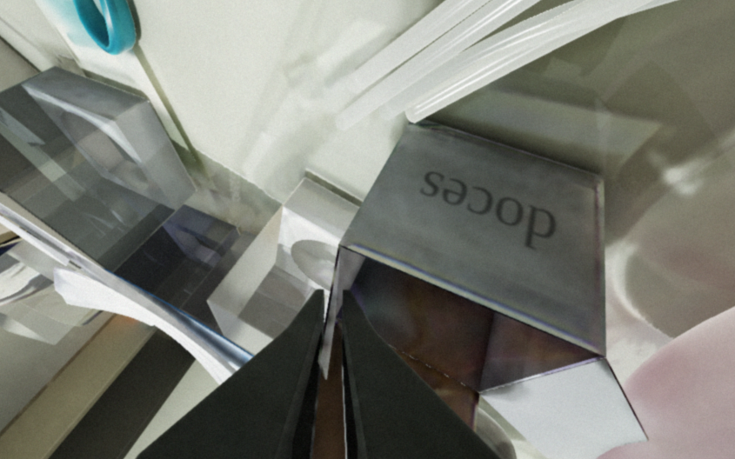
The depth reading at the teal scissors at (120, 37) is 139 mm.
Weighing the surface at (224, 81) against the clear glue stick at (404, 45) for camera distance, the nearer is the clear glue stick at (404, 45).
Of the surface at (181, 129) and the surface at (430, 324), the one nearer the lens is the surface at (430, 324).
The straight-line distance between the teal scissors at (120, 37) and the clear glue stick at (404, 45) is 147 mm.
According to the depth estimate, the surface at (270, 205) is 230 mm from the camera.
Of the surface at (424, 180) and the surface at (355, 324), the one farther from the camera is the surface at (424, 180).
